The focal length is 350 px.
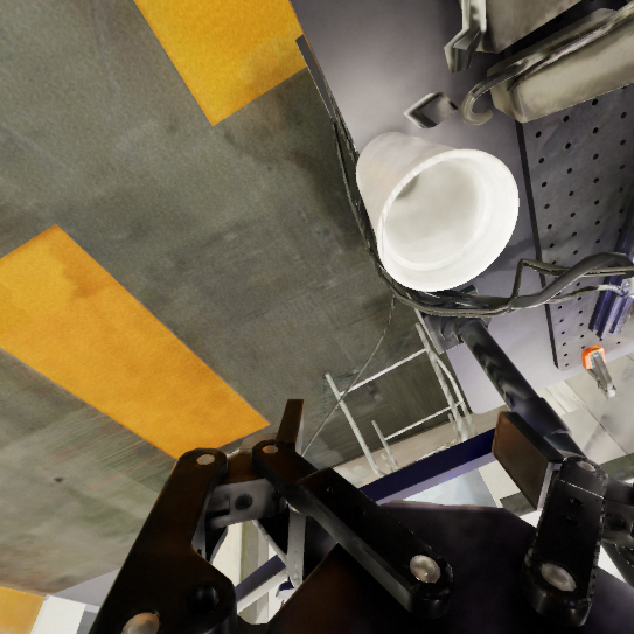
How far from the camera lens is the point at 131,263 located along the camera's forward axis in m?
1.276

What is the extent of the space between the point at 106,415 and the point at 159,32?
60.05 inches

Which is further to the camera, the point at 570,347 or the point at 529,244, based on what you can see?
the point at 570,347

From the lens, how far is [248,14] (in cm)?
93.9

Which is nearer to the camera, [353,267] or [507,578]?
[507,578]

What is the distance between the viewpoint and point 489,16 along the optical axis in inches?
9.89

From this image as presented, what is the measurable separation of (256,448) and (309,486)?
28 millimetres

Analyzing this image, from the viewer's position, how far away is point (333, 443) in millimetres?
2003

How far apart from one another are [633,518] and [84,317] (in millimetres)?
1612

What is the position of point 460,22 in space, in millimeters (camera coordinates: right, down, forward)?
(115, -229, 285)

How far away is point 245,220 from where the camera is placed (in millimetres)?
1227

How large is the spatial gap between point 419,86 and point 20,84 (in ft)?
3.790

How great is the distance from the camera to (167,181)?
113.9 centimetres

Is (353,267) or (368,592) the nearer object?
(368,592)

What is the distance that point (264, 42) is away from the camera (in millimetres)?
971

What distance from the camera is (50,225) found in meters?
1.182

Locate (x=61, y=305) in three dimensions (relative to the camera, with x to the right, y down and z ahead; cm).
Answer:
(-93.9, -3.3, 134.1)

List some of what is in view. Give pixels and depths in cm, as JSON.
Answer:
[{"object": "dark cord", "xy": [476, 91], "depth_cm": 26.1}, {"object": "beige rectangular block", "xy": [585, 79], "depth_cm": 26.3}, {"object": "cup", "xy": [424, 248], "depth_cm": 27.7}]
